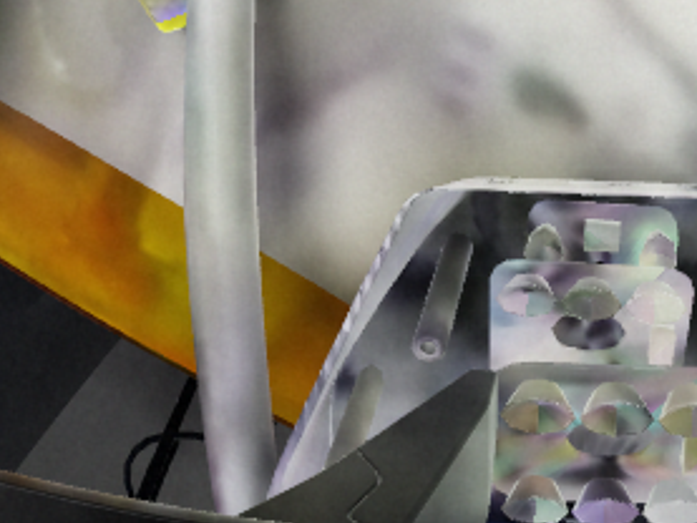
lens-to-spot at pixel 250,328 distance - 6.0 inches
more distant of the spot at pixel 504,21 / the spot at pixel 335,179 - The spot at pixel 335,179
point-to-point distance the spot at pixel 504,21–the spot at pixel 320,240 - 2.7 inches
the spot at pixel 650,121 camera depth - 5.9 inches
